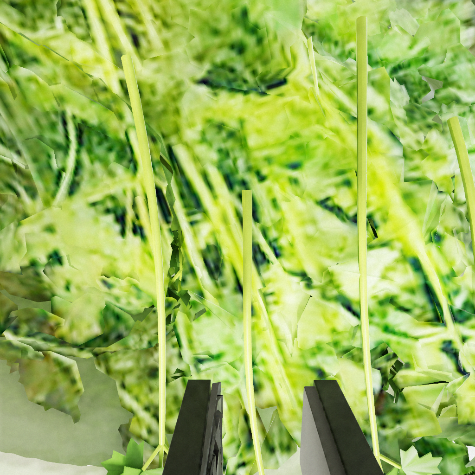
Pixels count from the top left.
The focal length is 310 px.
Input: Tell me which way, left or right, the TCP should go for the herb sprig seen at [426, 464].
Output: right
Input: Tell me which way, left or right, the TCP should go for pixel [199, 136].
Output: left
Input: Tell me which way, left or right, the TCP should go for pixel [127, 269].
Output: left
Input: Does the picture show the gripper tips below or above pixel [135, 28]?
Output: below
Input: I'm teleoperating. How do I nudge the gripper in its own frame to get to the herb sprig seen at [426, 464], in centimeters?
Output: right 7.1 centimeters, down 4.6 centimeters, forward 2.7 centimeters
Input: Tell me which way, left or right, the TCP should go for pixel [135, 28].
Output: left
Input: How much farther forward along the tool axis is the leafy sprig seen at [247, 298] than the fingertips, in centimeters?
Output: 4.3 centimeters
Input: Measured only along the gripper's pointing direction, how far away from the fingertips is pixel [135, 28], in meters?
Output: 0.082 meters
